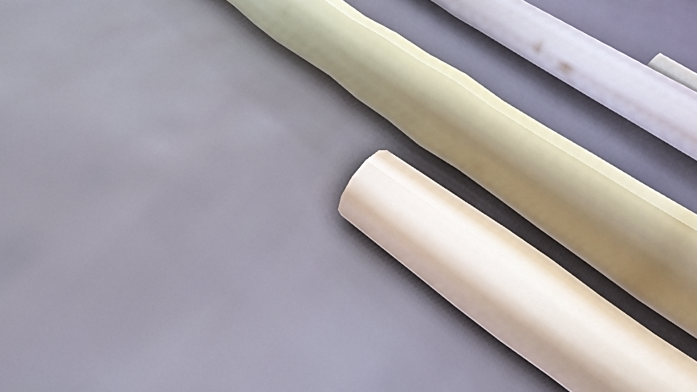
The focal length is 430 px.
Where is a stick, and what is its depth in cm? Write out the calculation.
Location: (613, 348)
Edges: (548, 375), (602, 296)
Size in the image = √((602 - 548)² + (375 - 296)²) = 96 px
True size ≈ 1.2 cm
Distance = focal length × true size / size in the image = 430 × 1.2 / 96 = 5.4 cm
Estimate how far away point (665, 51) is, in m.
0.117
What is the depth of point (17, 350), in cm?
5.3
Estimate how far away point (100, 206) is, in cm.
6.7
